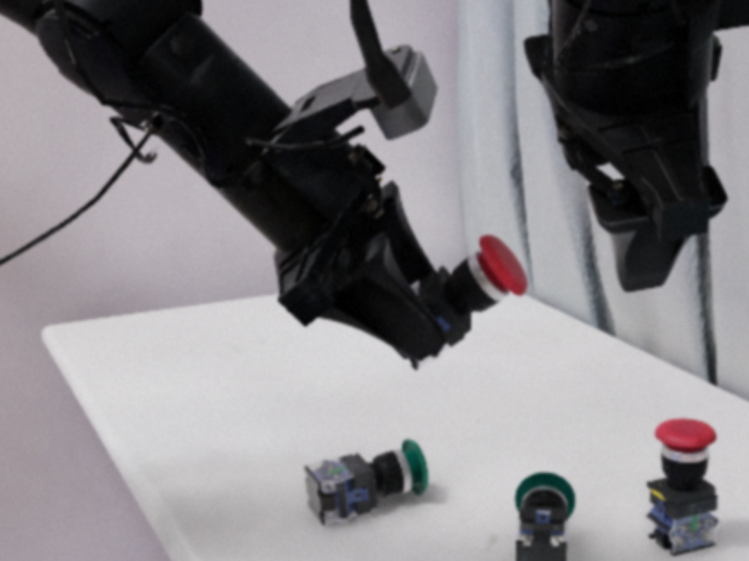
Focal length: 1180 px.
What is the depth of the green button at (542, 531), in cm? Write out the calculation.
Real size ≈ 2.9 cm
Opposite edges: (518, 531), (567, 531)
Apparent size = 567 - 518 = 49 px
Depth = focal length · real size / apparent size = 1180 · 2.9 / 49 = 69.8 cm
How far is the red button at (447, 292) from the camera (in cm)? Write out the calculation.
Real size ≈ 3.7 cm
Opposite edges: (432, 272), (471, 324)
Apparent size = √((471 - 432)² + (324 - 272)²) = 65 px
Depth = focal length · real size / apparent size = 1180 · 3.7 / 65 = 67.2 cm
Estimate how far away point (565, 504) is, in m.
0.73
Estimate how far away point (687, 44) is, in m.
0.46
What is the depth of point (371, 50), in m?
0.39
